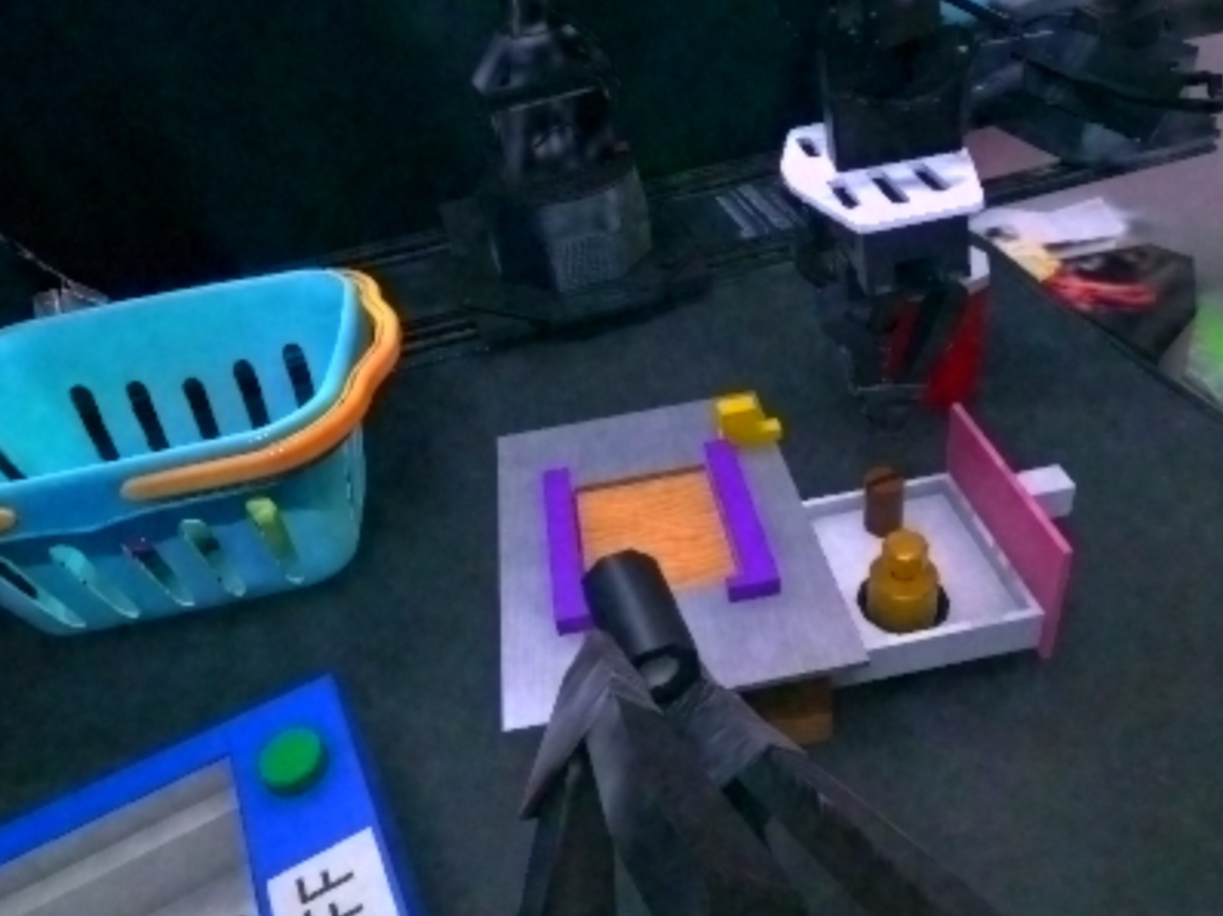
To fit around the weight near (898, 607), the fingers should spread 3.0 cm.
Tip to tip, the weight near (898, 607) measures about 4.6 cm.
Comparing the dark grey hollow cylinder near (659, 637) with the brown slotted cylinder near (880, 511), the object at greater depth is the brown slotted cylinder.
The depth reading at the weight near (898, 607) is 39.8 cm.
